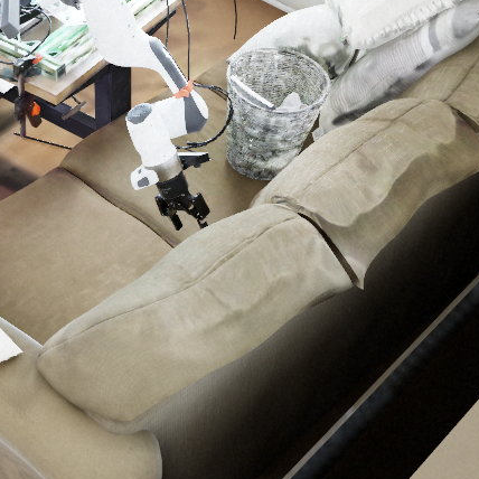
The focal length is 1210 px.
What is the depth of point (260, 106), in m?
3.088
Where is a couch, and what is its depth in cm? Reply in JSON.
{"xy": [280, 273], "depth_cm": 253.2}
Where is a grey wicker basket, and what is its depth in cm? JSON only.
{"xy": [236, 156], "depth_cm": 328.2}
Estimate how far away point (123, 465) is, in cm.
237.5
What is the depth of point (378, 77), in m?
3.202
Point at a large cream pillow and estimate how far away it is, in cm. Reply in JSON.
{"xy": [362, 0], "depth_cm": 317.3}
